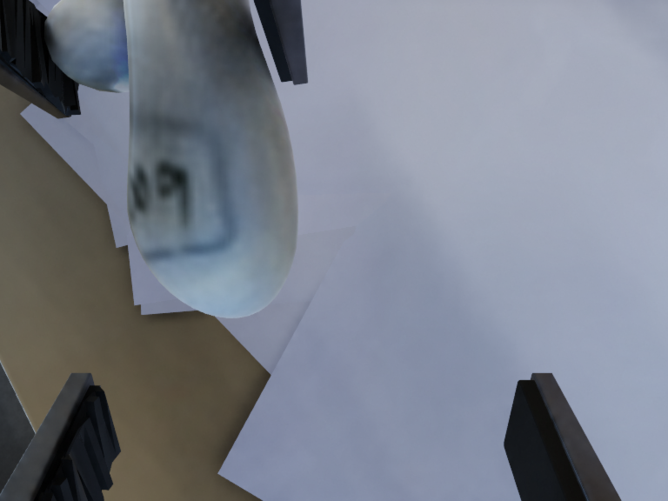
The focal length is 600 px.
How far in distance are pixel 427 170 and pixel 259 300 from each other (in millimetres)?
166

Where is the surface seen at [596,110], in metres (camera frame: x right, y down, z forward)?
(0.125, -0.066, 0.290)

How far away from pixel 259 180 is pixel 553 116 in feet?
0.676

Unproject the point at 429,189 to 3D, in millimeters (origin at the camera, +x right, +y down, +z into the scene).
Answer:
(45, -29, 289)

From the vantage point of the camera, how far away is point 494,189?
287 millimetres

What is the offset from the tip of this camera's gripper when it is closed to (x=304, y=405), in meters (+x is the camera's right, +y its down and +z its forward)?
(-0.009, 0.039, 0.158)

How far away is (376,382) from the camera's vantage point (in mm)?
279

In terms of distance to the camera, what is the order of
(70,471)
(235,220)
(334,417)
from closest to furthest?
(70,471) → (235,220) → (334,417)

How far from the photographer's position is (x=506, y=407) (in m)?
0.275

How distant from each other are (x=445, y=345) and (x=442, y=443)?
0.144ft

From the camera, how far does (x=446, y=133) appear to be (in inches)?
11.51

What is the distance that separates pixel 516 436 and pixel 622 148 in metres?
0.213

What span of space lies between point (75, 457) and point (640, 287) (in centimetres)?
25.6

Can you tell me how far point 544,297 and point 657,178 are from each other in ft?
0.253

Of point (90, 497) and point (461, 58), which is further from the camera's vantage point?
point (461, 58)

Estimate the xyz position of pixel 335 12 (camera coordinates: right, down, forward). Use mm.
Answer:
(1, -119, 302)

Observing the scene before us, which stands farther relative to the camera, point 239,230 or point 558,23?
point 558,23

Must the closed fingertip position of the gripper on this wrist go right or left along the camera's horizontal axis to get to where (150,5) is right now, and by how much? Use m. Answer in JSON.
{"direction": "left", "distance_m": 0.034}

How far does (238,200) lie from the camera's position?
12.9 centimetres

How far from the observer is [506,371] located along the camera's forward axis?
0.277m

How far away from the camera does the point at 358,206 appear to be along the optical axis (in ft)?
0.952

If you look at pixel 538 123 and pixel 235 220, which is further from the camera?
pixel 538 123

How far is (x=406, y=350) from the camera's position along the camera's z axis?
0.920 ft

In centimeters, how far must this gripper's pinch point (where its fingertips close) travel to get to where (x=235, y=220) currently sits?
4.3

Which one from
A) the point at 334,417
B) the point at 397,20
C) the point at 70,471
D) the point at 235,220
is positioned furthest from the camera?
the point at 397,20

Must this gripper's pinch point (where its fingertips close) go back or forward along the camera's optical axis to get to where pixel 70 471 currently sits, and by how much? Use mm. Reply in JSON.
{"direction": "back", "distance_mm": 23}

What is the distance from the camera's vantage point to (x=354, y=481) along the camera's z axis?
10.81 inches
